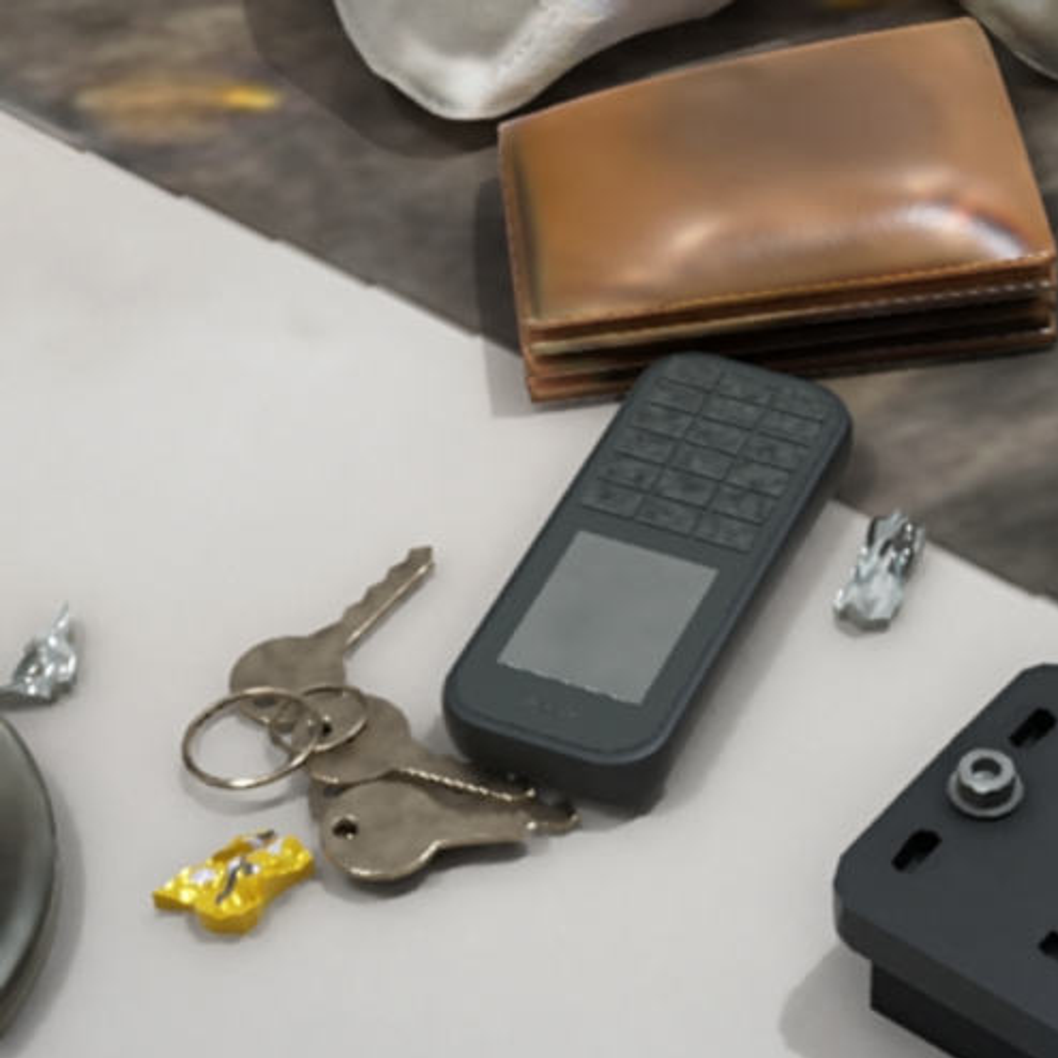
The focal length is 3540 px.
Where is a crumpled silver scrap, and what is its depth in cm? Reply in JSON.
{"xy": [43, 662], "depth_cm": 67.3}
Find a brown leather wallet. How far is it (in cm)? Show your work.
Pixel: (684, 191)
Edges: (507, 241), (1034, 178)
Span in pixels = √((1034 − 507)² + (241 − 178)²) = 531 px
Real span ≈ 10.9 cm
Distance from the camera = focal length × real span / span in pixels = 3540 × 10.9 / 531 = 72.7 cm
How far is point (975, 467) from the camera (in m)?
0.708
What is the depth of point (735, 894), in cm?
63.6
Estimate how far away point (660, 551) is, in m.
0.674
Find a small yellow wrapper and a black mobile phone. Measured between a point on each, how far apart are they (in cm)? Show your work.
Small yellow wrapper: pixel (232, 902), depth ≈ 63.2 cm
Black mobile phone: pixel (675, 620), depth ≈ 66.1 cm
Difference in the image plane ≈ 9.4 cm
Depth difference = 66.1 − 63.2 = 2.9 cm
Distance = √(difference in the image plane² + depth difference²) = √(9.4² + 2.9²) = 9.8 cm
